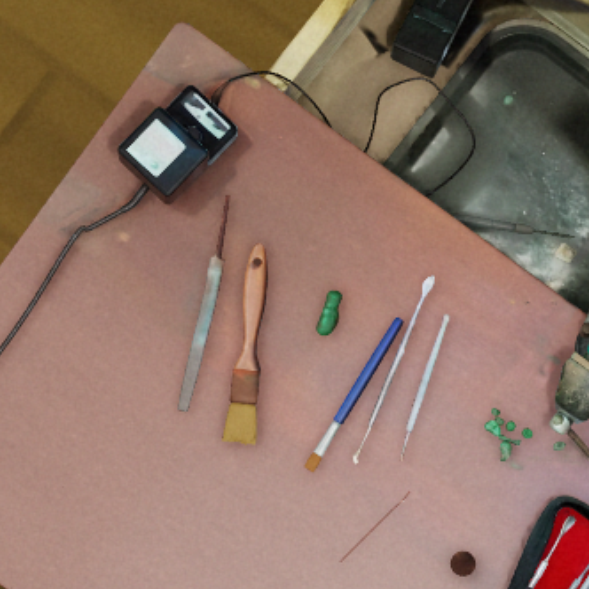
Estimate depth: the point at (316, 284). Reply in plain English. The range from the camera to the point at (316, 284) is 4.45 m.
how far away is the point at (526, 309) from the camera in this shot
Reply in plain English. From where the picture was taken, the point at (526, 309) is about 4.45 m away.
How far from the camera would you say the wooden handled brush near (233, 430) is? Reply in plain English. In camera coordinates, the wooden handled brush near (233, 430) has a depth of 4.42 m.
Estimate how far from the lens the point at (77, 267) is. Reply in plain English. The estimated depth of the point at (77, 267) from the camera is 4.45 m.
I'd like the distance from the camera to the point at (380, 389). Reply in plain English. The point at (380, 389) is at a depth of 4.44 m.
Looking at this photo, what's the depth of the point at (373, 293)? Reply in plain English. In this image, the depth of the point at (373, 293) is roughly 4.45 m.
What depth does the camera see the point at (378, 25) at? Reply in plain English. The point at (378, 25) has a depth from the camera of 4.68 m.
How far away from the viewer does the point at (380, 86) sit? Reply in plain English. Along the camera's viewing axis, the point at (380, 86) is 4.67 m out.
